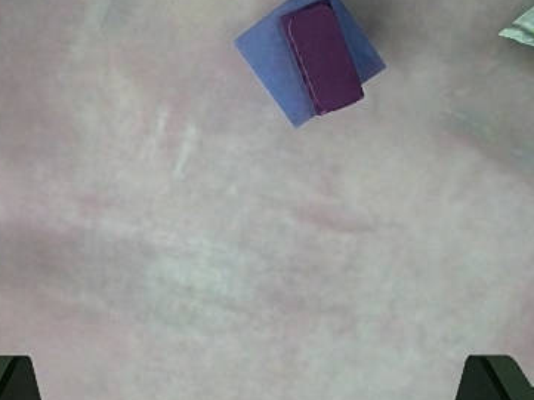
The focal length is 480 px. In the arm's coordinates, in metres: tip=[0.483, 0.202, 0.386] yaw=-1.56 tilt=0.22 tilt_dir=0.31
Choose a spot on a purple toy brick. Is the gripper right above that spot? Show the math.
Purple toy brick: at (311, 31)
Spot straight below the gripper: (265, 125)
Offset right in the picture ≈ 0.025 m
Offset up in the picture ≈ 0.070 m
Picture right, in the arm's axes = (cos(yaw), sin(yaw)) = (cos(-1.56), sin(-1.56)) = (0.011, -1.000)
Picture up, in the arm's axes = (-sin(yaw), cos(yaw)) = (1.000, 0.011)
Move = offset right × picture right + offset up × picture up = 0.025 × (0.011, -1.000) + 0.070 × (1.000, 0.011) = (0.070, -0.024) m
New position = tip + move = (0.483, 0.202) + (0.070, -0.024) = (0.553, 0.178) m
Length of the move = √(0.070² + (-0.024)²) = 0.074 m
Lined up (within 0.02 m)? 0.074 ≥ 0.02, so no
